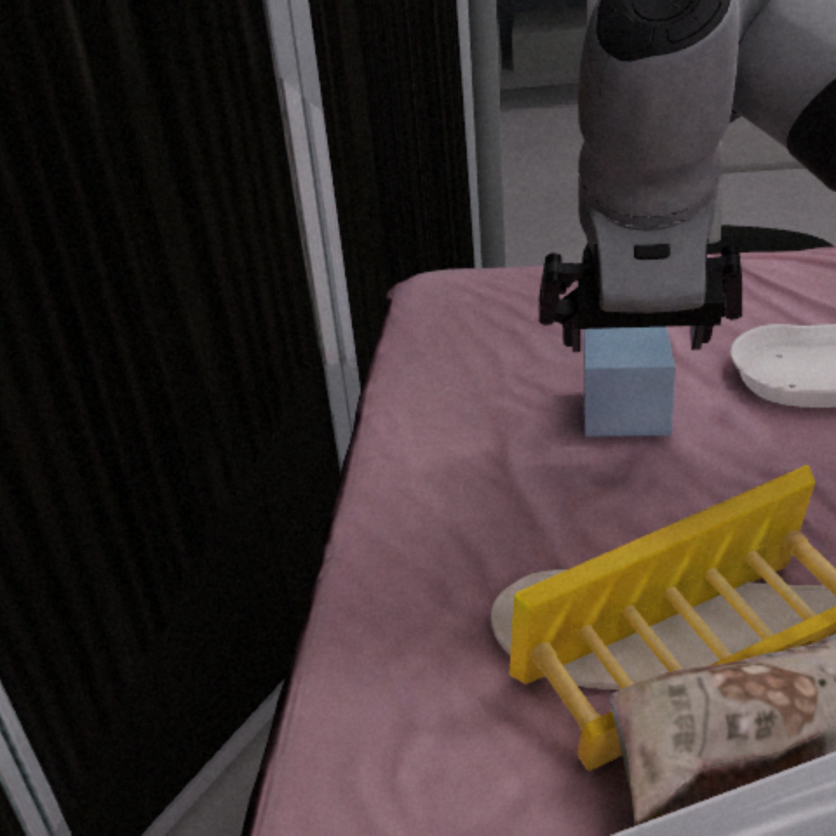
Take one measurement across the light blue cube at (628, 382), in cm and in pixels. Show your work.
True size ≈ 7.1 cm
Opposite edges: (583, 382), (673, 382)
Size in the image = 673 - 583 = 90 px
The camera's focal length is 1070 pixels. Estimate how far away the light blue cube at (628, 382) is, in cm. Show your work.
Depth = focal length * true size / size in the image = 1070 * 7.1 / 90 = 84.4 cm
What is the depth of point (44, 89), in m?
1.03
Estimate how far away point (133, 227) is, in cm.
115.9
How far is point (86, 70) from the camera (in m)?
1.06
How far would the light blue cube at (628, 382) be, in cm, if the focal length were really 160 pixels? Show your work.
Depth = focal length * true size / size in the image = 160 * 7.1 / 90 = 12.6 cm
